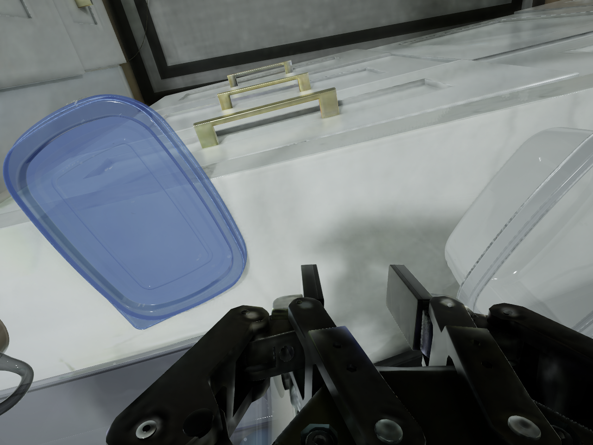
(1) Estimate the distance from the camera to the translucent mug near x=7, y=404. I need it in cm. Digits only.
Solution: 24.8
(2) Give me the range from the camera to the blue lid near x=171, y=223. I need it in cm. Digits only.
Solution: 25.0
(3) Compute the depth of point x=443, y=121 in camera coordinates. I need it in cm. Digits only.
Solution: 24.1
